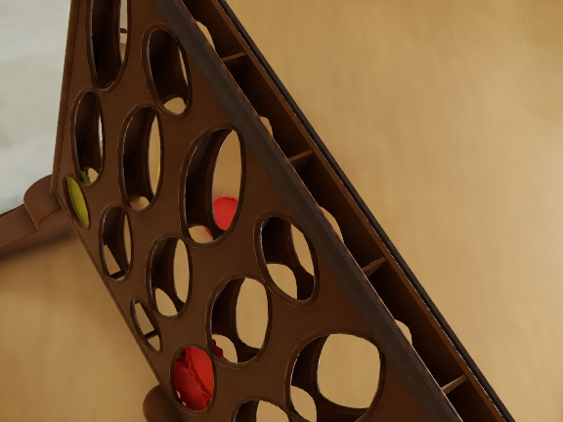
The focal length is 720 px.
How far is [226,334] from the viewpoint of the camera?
0.943 feet

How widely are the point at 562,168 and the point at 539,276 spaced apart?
0.11 metres

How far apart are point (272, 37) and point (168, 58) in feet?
1.04

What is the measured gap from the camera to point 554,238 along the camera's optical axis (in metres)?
0.54

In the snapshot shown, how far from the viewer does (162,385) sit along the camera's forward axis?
0.34 m

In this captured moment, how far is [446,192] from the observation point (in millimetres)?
531

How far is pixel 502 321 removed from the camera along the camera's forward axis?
491 mm

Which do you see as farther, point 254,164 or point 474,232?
point 474,232

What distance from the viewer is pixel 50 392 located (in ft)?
1.24

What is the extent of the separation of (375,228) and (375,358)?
0.28 metres

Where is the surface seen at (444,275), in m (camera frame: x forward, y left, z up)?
(0.494, -0.111, -0.044)

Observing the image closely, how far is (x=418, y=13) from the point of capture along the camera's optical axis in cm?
61.8

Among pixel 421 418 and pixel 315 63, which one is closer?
pixel 421 418

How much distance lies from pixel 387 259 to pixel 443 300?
1.027 feet

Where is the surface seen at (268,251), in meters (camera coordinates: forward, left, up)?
(0.235, 0.004, -0.013)

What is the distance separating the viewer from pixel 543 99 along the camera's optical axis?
0.62 metres

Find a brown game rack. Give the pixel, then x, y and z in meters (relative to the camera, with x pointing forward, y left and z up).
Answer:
[275, 168], at (0.190, 0.002, 0.011)

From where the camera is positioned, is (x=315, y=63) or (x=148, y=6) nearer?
(x=148, y=6)
